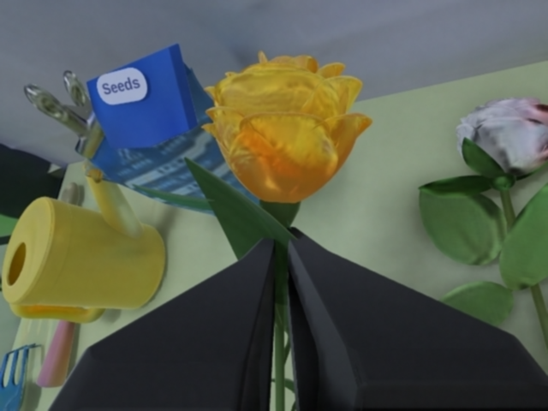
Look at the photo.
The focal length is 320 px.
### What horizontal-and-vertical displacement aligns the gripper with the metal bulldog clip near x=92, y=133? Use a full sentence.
Move 0.111 m left and 0.014 m up to align with the metal bulldog clip near x=92, y=133.

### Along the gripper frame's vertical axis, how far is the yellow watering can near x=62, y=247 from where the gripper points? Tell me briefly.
It's 0.087 m down.

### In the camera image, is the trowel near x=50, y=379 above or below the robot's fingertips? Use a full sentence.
In the camera image, the trowel near x=50, y=379 is below the robot's fingertips.

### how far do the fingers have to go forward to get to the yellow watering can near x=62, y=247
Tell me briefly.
Around 0.127 m forward.

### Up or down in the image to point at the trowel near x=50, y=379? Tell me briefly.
Head down to aim at the trowel near x=50, y=379.

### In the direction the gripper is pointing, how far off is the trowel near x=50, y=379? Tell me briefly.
About 0.146 m, forward only.

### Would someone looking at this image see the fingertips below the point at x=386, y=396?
No.

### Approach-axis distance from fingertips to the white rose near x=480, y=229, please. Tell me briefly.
It's 0.063 m.

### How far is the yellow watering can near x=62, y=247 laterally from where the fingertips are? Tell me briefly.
Roughly 0.176 m left.

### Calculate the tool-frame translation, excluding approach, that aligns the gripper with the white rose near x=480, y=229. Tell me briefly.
Move 0.114 m right and 0.031 m down.

